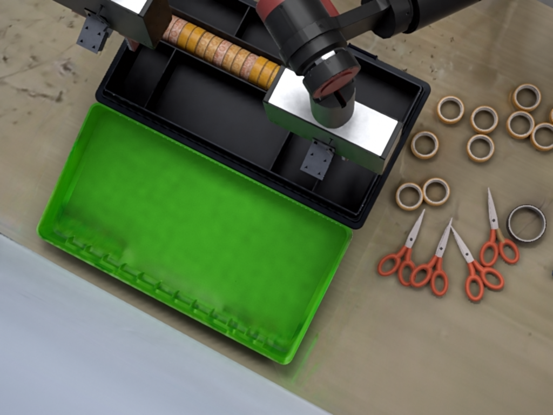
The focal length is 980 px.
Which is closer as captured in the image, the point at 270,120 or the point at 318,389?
the point at 270,120

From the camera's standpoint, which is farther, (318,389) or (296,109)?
(318,389)

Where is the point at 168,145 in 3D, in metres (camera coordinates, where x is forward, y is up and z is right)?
(1.259, 0.079, -0.139)

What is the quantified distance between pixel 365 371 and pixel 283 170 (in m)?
0.276

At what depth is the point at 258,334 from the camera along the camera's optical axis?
1.255m

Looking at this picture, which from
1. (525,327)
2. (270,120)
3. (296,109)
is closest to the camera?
(296,109)

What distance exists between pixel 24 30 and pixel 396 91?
0.516 meters

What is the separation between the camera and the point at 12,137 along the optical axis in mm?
1319

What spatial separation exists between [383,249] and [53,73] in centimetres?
50.2

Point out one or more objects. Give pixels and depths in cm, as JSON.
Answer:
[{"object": "orange scissors", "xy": [429, 271], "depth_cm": 124.5}, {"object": "dark brown tape roll", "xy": [541, 216], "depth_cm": 124.5}, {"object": "orange tape roll", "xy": [483, 136], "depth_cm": 126.1}]

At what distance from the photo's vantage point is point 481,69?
128.5cm

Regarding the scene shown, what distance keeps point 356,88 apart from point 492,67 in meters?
0.194

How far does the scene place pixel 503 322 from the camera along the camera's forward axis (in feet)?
4.071

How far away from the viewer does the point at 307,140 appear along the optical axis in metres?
1.222

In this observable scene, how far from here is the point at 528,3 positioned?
1.292 metres

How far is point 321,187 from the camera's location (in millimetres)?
1213

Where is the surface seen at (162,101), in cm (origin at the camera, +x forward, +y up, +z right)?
(124.2, 13.4, -14.4)

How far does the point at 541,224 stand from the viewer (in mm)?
1253
